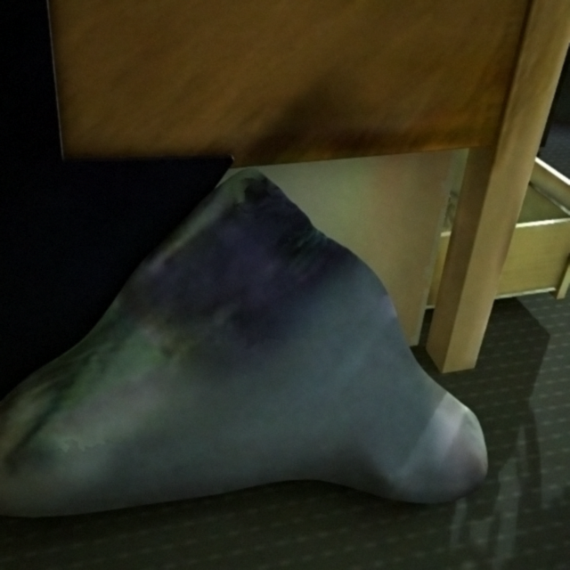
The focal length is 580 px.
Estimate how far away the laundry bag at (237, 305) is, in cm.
67.7
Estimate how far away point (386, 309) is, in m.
0.773
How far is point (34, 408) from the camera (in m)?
0.644
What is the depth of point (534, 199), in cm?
108.0
